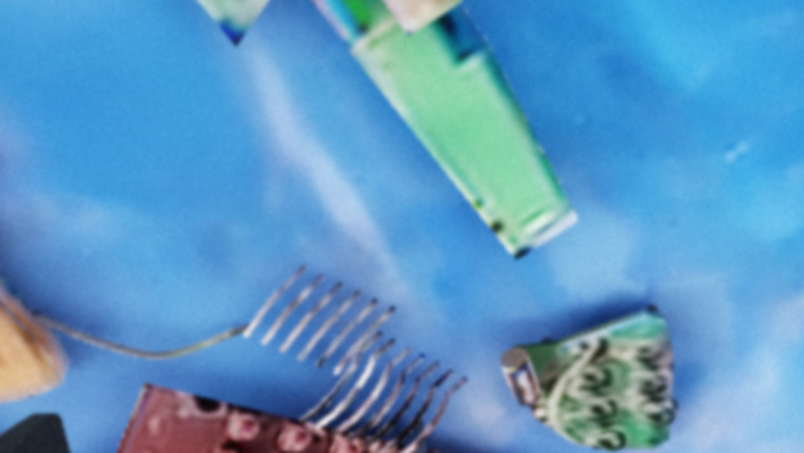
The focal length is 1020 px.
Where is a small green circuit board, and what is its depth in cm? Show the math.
Pixel: (605, 389)
Opposite edges: (531, 412), (672, 370)
Span in pixels = sqrt((672 - 531)^2 + (412 - 370)^2) = 147 px
Physical span: about 3.6 cm
Distance = focal length * physical span / span in pixels = 1020 * 3.6 / 147 = 25.0 cm
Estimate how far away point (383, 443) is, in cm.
25.4
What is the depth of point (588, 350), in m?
0.243
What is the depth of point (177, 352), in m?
0.244
